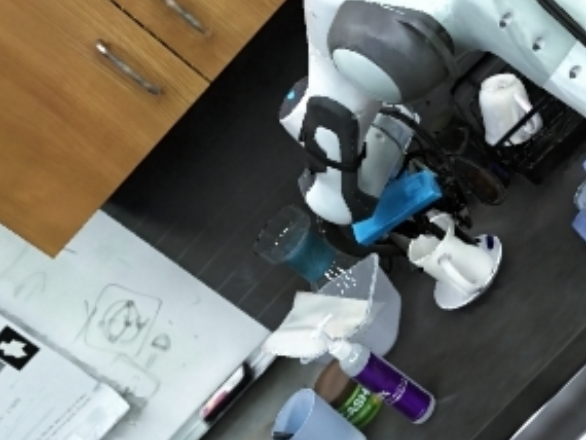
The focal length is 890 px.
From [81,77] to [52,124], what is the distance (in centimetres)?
7.8

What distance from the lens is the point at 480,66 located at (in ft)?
5.255

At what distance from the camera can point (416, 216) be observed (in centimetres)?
128.6

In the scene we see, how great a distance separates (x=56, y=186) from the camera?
129.8 centimetres

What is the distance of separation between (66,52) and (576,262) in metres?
0.752

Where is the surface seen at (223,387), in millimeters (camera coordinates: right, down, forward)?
(-143, 352, 1943)

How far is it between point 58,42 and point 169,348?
86.1cm

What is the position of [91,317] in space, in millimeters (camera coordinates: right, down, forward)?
(-400, 194, 1872)

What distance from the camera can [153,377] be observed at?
1939 mm

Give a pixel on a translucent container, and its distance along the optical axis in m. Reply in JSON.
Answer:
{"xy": [367, 276], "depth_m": 1.546}

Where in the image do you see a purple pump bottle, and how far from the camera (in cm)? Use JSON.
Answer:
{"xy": [393, 391], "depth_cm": 123.8}

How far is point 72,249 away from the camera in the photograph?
181.3 centimetres

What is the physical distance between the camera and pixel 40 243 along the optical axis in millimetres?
1329

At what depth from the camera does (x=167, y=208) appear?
164.7 centimetres

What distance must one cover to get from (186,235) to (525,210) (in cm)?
63.0

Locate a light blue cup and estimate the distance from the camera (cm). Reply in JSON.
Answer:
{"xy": [305, 414], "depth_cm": 137.2}

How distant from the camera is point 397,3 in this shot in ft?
2.213
